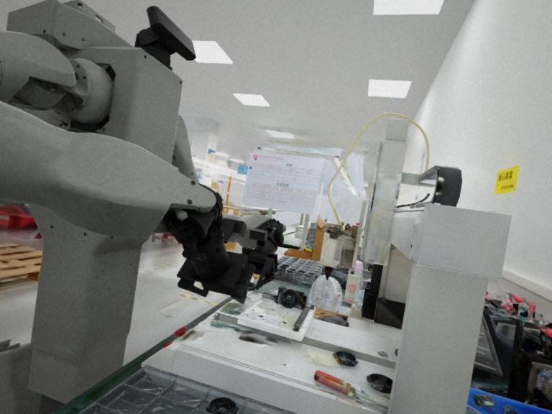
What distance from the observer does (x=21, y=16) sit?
756 millimetres

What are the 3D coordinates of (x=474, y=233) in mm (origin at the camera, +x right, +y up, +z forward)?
(289, -39, 452)

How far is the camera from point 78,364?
2.501 ft

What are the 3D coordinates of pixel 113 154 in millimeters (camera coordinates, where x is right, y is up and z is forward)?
(-188, 60, 360)

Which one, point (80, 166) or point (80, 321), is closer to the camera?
point (80, 166)

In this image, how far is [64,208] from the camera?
0.35m

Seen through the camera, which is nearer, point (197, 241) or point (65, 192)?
point (65, 192)

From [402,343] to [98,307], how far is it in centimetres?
71.9

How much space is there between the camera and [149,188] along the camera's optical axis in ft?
1.20

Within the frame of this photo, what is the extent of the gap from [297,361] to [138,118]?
651 millimetres

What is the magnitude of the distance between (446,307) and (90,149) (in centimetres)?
51.8

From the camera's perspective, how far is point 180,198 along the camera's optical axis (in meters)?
0.38

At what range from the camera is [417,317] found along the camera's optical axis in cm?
46.7

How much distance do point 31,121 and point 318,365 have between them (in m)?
0.61

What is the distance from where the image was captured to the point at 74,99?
2.312ft

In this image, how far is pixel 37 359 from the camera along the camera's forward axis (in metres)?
0.80

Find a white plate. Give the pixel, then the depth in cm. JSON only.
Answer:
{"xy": [264, 310], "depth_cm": 77.8}
